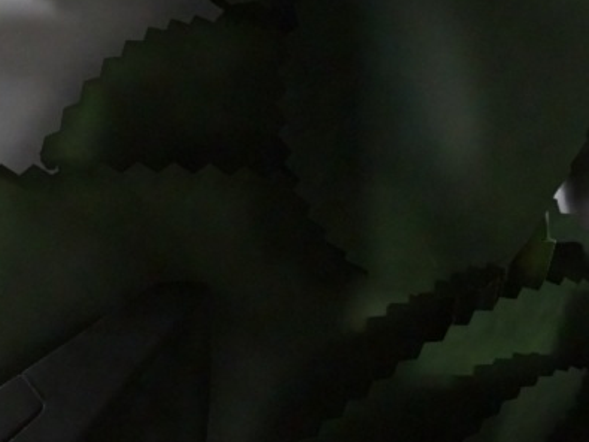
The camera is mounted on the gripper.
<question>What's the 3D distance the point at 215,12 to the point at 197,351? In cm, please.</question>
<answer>6.0cm</answer>
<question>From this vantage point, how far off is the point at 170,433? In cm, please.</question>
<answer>8.8cm</answer>
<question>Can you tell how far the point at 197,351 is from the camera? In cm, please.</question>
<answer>9.6cm</answer>
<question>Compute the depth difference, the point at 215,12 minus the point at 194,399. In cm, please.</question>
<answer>4.1cm</answer>
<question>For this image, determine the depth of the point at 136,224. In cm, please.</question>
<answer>10.1cm</answer>
